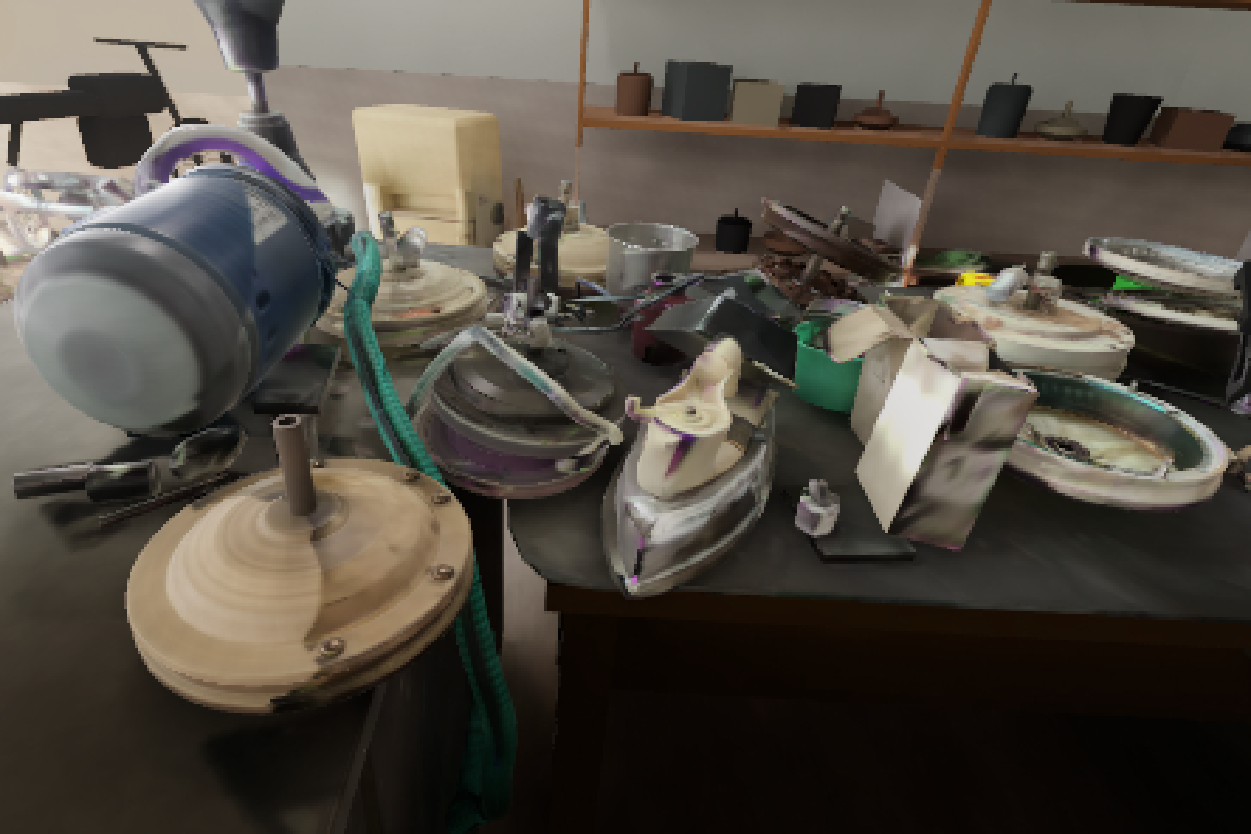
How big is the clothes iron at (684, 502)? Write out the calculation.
Physical size ≈ 19.2 cm
Endpoints: (663, 594), (724, 335)
Size in the image = √((724 - 663)² + (594 - 335)²) = 266 px
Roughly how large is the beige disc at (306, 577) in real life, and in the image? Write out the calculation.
Physical size ≈ 18.2 cm
Endpoints: (182, 695), (419, 471)
Size in the image = √((419 - 182)² + (695 - 471)²) = 326 px
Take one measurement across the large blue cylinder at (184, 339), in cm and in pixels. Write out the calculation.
Physical size ≈ 24.9 cm
Endpoints: (184, 171), (184, 498)
Size in the image = 498 - 171 = 327 px
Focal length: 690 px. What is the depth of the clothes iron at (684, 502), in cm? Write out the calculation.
Distance from the camera = focal length · physical size / size in the image = 690 · 19.2 / 266 = 49.8 cm
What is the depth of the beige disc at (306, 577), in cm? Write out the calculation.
Distance from the camera = focal length · physical size / size in the image = 690 · 18.2 / 326 = 38.5 cm
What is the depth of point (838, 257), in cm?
78.3
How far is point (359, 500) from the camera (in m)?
0.407
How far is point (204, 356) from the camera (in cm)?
44.9
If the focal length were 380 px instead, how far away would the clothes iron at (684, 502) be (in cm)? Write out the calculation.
Distance from the camera = focal length · physical size / size in the image = 380 · 19.2 / 266 = 27.4 cm
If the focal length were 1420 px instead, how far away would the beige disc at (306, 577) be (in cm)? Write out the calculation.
Distance from the camera = focal length · physical size / size in the image = 1420 · 18.2 / 326 = 79.3 cm
